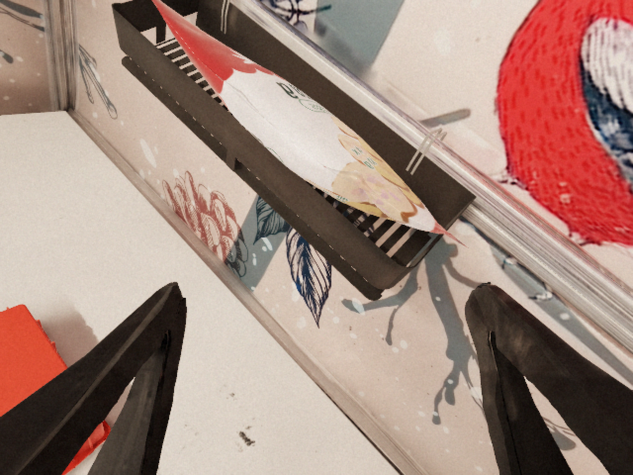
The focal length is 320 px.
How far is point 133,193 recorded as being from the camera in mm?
651

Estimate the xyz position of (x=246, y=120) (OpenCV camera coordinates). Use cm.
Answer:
(-4.8, -8.1, 22.1)

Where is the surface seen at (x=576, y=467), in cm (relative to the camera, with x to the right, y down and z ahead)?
(31.7, 28.1, 39.3)

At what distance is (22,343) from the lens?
367 millimetres

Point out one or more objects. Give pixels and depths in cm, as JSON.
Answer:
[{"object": "black basket", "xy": [157, 64], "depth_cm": 31.6}]

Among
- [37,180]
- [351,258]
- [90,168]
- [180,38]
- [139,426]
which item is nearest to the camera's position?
[139,426]

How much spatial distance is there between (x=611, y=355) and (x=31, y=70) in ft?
3.54

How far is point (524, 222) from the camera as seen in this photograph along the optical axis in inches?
11.45

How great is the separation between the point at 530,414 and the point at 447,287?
1.129 ft

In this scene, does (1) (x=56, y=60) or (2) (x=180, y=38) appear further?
(1) (x=56, y=60)

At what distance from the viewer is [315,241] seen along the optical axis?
303mm

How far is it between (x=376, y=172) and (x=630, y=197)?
0.25m

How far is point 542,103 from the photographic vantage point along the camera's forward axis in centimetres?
29.6

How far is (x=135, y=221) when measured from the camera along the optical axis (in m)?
0.61

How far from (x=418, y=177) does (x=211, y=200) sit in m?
0.43

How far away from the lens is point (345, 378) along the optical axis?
22.94 inches

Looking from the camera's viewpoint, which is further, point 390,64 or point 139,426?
point 390,64

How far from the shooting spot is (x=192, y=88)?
29.8 cm
